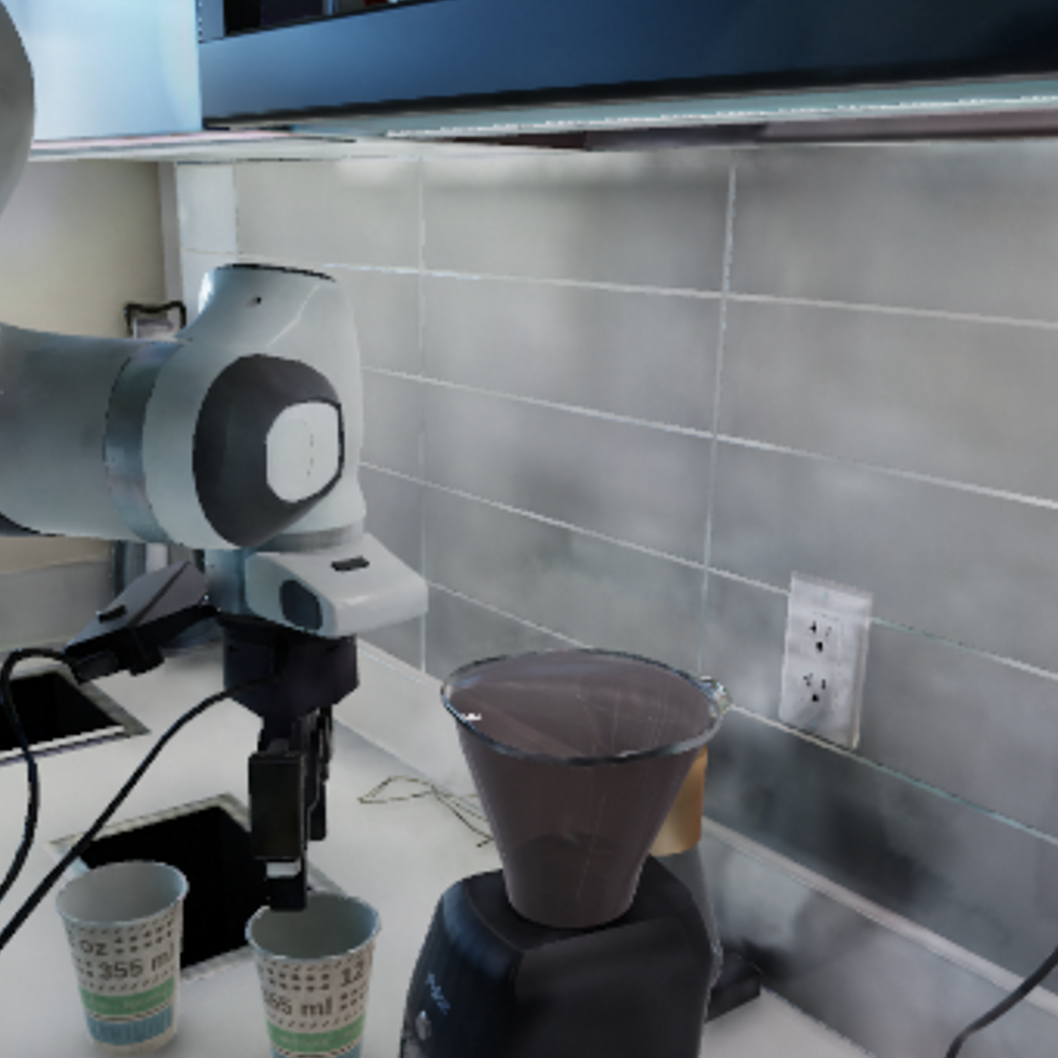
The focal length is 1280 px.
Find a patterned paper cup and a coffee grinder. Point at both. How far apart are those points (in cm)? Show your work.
Patterned paper cup: pixel (321, 994), depth ≈ 82.7 cm
Coffee grinder: pixel (603, 966), depth ≈ 63.8 cm
Offset in the image plane ≈ 18.5 cm
Depth offset = 82.7 − 63.8 = 18.9 cm
Distance = √(offset in the image plane² + depth offset²) = √(18.5² + 18.9²) = 26.4 cm
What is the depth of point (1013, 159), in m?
0.74
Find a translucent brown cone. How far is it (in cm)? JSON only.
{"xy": [560, 718], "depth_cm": 60.3}
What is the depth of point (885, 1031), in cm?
90.3
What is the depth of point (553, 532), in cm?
113.8
